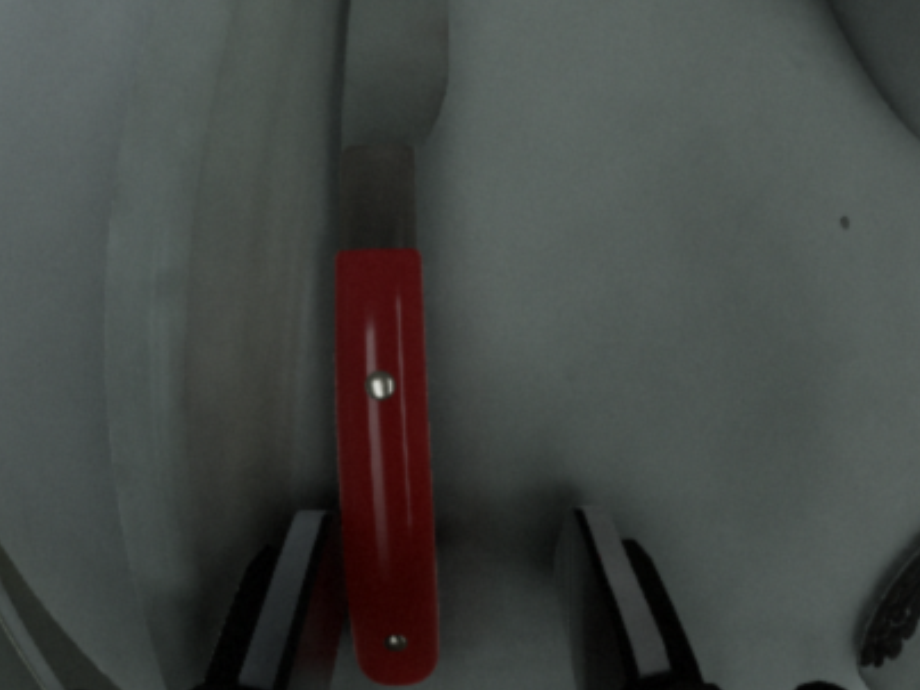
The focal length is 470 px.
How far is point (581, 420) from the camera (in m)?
0.082
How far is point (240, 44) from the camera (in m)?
0.051
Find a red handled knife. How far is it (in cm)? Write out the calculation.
Location: (367, 374)
Opposite edges: (335, 309), (423, 310)
Span in the image = √((423 - 335)² + (310 - 309)²) = 88 px
True span ≈ 1.3 cm
Distance from the camera = focal length × true span / span in the image = 470 × 1.3 / 88 = 6.9 cm
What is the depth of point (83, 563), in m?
0.097
